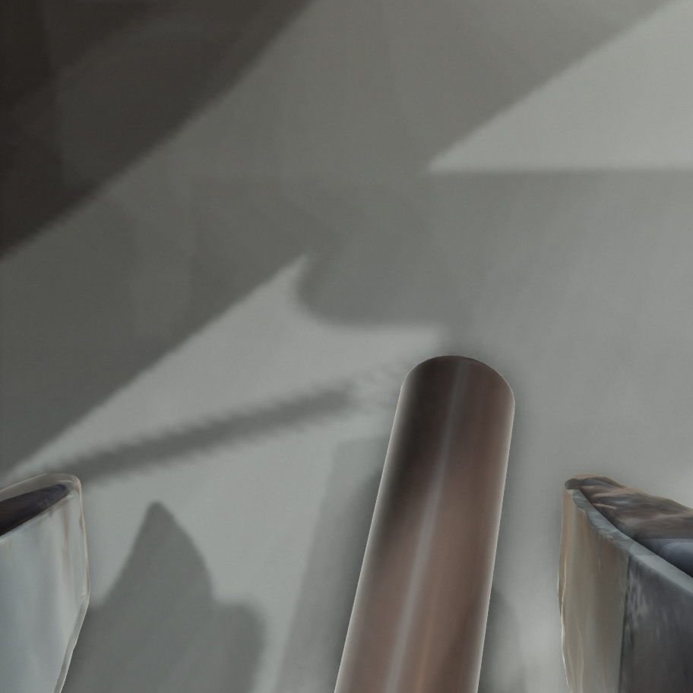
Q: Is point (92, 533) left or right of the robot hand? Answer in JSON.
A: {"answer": "left"}
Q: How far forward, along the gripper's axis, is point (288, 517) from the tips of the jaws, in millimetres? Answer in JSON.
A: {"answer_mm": 15}
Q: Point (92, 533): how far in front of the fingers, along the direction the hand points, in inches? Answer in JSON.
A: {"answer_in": 0.5}
